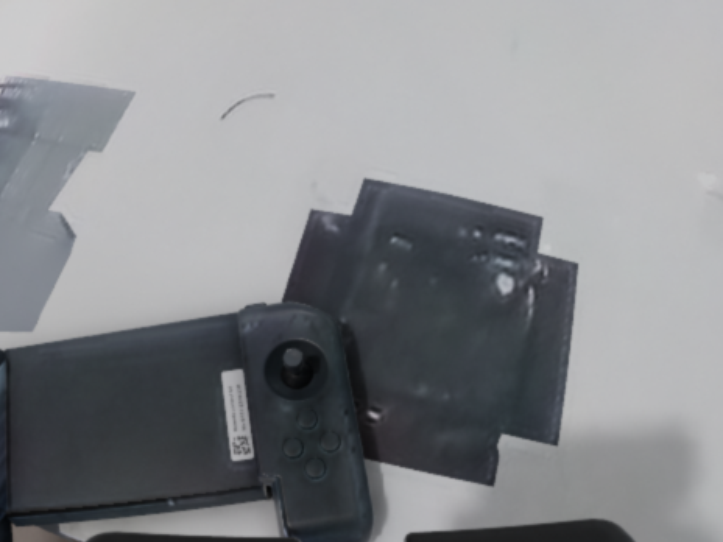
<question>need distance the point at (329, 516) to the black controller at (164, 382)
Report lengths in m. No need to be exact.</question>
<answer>0.10 metres</answer>
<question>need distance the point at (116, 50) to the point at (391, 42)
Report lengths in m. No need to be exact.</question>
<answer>0.19 metres</answer>
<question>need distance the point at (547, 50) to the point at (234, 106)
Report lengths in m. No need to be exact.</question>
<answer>0.21 metres</answer>
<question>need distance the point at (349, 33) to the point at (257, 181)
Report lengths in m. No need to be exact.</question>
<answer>0.13 metres</answer>
